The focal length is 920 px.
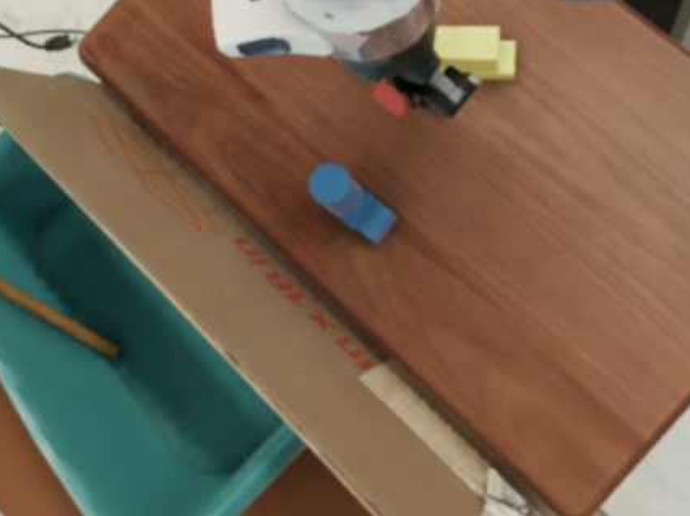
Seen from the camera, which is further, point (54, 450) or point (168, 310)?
point (168, 310)

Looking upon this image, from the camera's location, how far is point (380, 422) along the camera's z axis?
0.693m

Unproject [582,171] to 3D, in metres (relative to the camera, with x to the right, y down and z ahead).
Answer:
(0.191, -0.071, 0.739)

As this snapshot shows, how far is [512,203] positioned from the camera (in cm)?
74.7

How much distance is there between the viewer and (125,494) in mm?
806

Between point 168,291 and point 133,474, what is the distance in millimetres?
273

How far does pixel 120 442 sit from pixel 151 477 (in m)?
0.043

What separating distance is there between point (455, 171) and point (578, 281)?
0.133 meters

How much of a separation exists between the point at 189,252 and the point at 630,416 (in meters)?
0.358

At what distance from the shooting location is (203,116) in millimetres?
810

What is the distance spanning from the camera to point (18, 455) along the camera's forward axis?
0.955 m

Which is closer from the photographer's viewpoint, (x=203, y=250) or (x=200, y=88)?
(x=203, y=250)

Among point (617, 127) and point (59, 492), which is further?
point (59, 492)

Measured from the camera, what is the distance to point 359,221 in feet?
2.404

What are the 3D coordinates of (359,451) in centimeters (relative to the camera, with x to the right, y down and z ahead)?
(1.0, 12.9, 63.4)

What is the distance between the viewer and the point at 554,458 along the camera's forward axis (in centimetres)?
71.8

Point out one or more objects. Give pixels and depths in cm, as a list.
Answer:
- cardboard panel [335,408]: 66.2 cm

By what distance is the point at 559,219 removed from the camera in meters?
0.738
